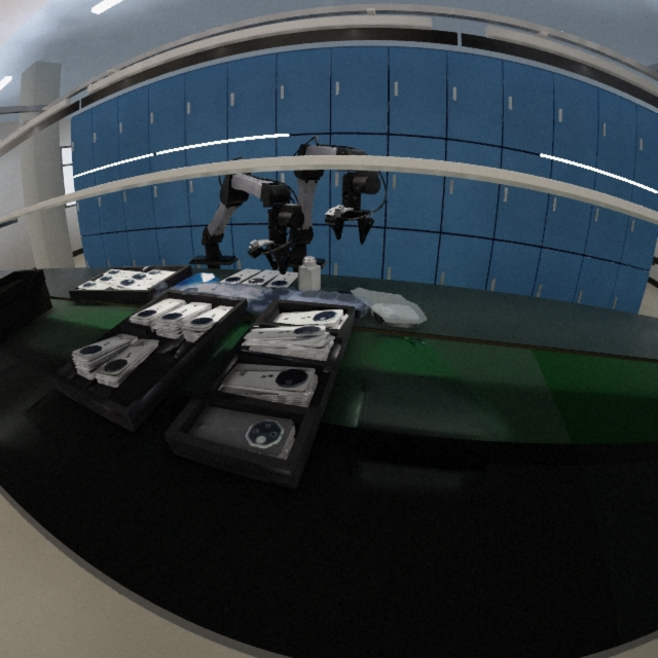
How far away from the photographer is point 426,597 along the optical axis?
27.9 centimetres

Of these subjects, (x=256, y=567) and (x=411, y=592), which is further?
(x=256, y=567)

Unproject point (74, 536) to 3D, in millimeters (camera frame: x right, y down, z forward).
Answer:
(-369, 300, 306)

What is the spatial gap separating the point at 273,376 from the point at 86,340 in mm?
625

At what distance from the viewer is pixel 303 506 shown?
1.316ft

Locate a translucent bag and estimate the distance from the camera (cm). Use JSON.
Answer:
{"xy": [405, 312], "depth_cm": 81.1}

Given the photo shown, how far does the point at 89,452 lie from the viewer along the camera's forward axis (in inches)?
17.52

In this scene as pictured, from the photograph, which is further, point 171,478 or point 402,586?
point 171,478

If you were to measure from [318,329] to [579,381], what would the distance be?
0.617 meters

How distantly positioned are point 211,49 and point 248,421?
104.6cm

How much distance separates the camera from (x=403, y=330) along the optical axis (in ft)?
2.567

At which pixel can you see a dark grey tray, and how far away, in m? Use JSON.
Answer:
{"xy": [133, 392], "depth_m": 0.579}

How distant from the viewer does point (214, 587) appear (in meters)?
0.289

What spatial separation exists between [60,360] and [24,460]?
0.358 m

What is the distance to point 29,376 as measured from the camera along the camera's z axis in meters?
0.609

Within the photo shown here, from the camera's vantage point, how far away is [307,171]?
1.040 metres

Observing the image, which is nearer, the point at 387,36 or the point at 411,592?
the point at 411,592

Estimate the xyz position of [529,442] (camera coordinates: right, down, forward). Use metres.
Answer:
(0.348, 0.197, 0.472)

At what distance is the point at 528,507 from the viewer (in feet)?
1.199
